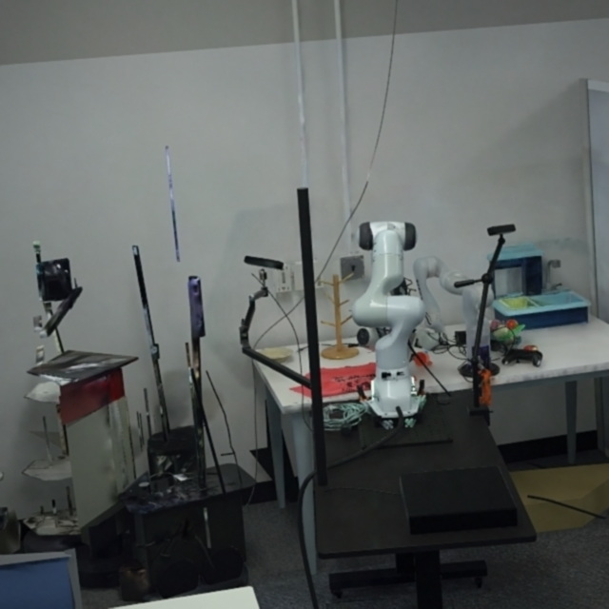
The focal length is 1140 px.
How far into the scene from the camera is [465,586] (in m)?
4.356

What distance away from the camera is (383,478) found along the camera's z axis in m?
3.556

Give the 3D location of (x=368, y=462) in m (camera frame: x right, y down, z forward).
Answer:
(0.207, 0.511, 3.680)

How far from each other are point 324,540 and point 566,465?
250.1 centimetres

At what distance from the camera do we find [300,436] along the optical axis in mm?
4358

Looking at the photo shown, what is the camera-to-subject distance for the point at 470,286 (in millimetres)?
4427

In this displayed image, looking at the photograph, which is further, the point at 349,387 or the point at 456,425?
the point at 349,387

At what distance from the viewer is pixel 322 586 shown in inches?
174.48

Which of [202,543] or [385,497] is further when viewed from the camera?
[202,543]

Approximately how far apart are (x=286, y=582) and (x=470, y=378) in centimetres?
107.8

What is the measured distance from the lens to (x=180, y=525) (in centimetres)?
434.5

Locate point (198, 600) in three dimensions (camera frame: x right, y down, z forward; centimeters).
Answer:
(-27.4, 76.4, 294.4)

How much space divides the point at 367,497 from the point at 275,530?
1587 millimetres

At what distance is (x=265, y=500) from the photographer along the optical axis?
5221mm

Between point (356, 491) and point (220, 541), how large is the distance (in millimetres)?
1129

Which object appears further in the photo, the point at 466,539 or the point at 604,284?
the point at 604,284

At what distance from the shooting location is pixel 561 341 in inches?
190.31

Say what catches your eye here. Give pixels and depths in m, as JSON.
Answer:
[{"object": "blue plastic toy sink", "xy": [524, 255], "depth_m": 5.117}, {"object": "wooden mug tree", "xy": [331, 354], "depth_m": 4.829}]
